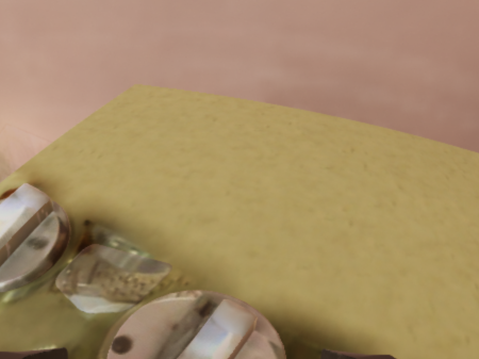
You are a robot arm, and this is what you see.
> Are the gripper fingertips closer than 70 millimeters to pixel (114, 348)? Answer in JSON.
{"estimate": true}
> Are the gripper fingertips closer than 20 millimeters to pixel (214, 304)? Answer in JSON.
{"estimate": false}
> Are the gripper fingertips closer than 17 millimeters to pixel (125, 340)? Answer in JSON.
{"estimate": false}
